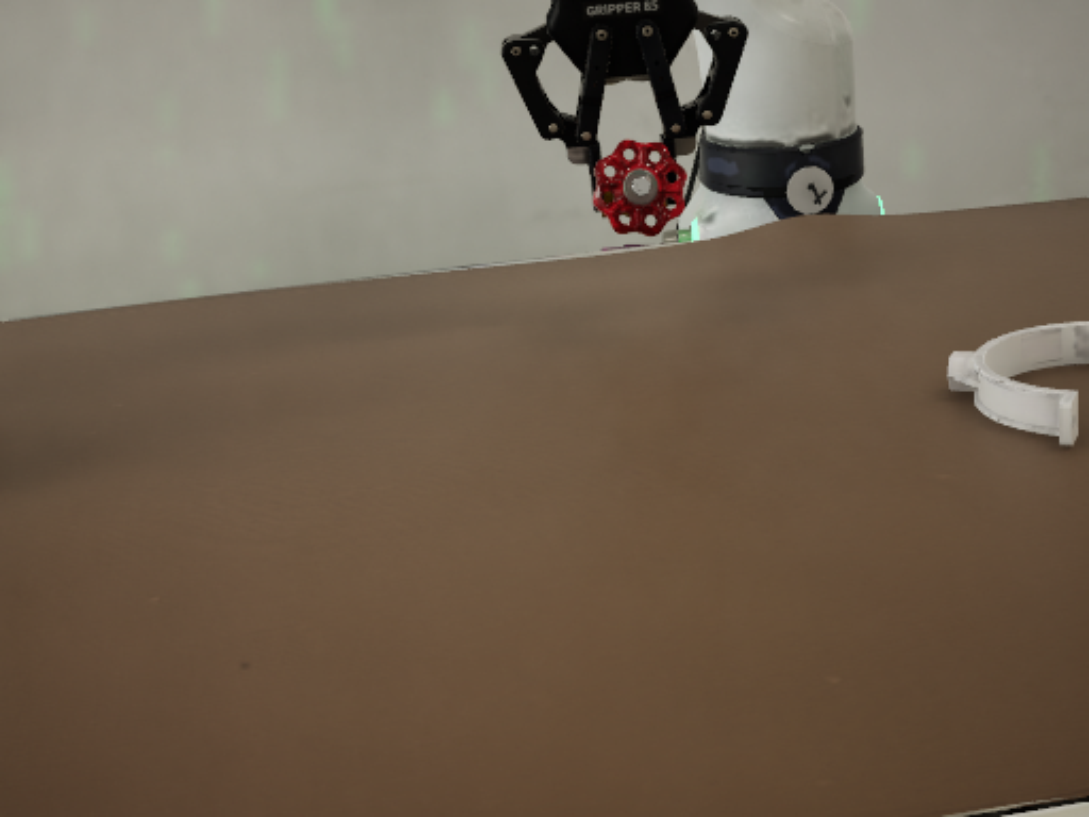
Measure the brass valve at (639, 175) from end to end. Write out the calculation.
Actual size ≈ 4.8 cm
Opposite edges: (636, 231), (642, 142)
Size in pixels = √((642 − 636)² + (231 − 142)²) = 89 px
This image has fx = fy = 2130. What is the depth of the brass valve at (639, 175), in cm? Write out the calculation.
Distance = focal length × actual size / size in pixels = 2130 × 4.8 / 89 = 114.9 cm
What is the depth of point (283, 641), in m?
0.832
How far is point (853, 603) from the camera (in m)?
0.816
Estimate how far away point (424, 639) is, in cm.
82.2
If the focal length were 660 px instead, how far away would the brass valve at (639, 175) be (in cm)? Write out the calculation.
Distance = focal length × actual size / size in pixels = 660 × 4.8 / 89 = 35.6 cm
